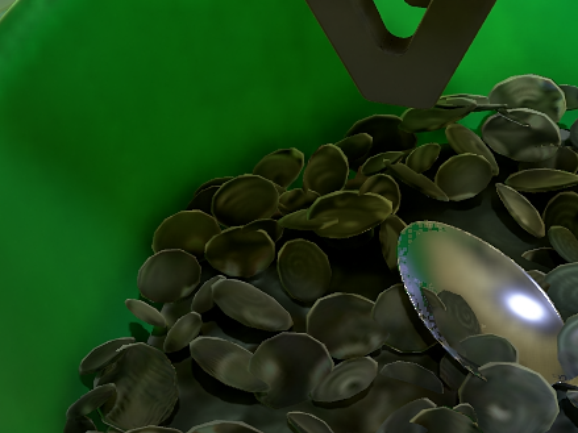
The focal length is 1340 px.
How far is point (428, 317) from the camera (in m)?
0.36
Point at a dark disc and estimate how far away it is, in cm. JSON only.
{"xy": [223, 257], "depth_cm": 39.8}
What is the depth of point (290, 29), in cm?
43.0
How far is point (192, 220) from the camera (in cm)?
40.6
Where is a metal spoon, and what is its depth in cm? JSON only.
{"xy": [424, 245], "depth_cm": 36.9}
